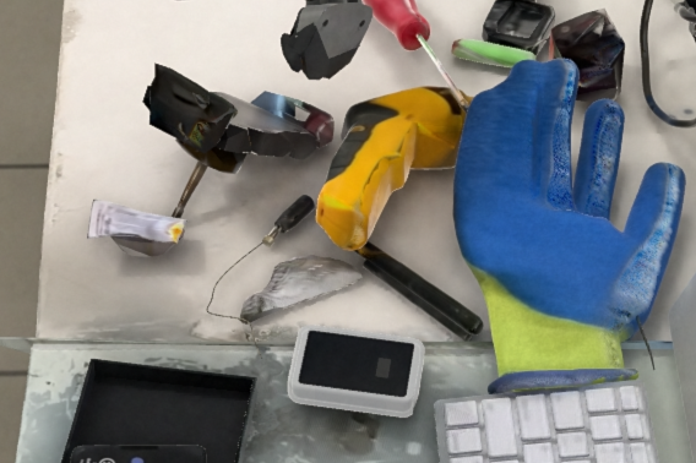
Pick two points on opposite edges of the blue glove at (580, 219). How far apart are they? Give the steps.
Actual size ≈ 13.7 cm
Edge pixels: (456, 231), (681, 211)
Apparent size = √((681 − 456)² + (231 − 211)²) = 226 px
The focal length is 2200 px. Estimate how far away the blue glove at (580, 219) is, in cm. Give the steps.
Distance from the camera = focal length × actual size ÷ apparent size = 2200 × 13.7 ÷ 226 = 133.4 cm
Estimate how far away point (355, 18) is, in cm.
129.9
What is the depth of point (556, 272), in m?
1.27
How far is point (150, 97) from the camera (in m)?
1.33
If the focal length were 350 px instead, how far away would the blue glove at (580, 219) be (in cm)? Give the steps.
Distance from the camera = focal length × actual size ÷ apparent size = 350 × 13.7 ÷ 226 = 21.2 cm
